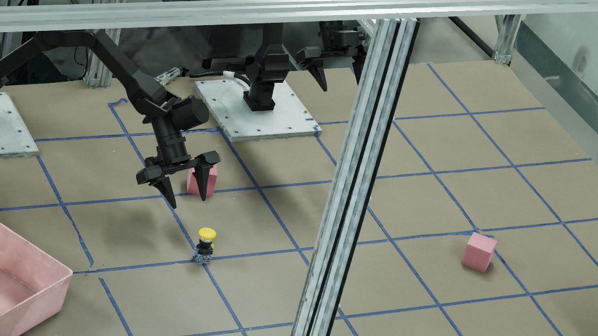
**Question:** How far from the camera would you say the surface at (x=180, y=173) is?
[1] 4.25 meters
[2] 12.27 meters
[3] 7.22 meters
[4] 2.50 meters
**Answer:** [1]

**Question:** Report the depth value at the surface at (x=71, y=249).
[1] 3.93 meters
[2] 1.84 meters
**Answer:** [1]

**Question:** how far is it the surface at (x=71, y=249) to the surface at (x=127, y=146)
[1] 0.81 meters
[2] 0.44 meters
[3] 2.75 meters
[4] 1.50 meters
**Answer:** [2]

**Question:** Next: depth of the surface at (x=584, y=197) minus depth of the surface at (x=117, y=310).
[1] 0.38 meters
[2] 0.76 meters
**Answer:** [2]

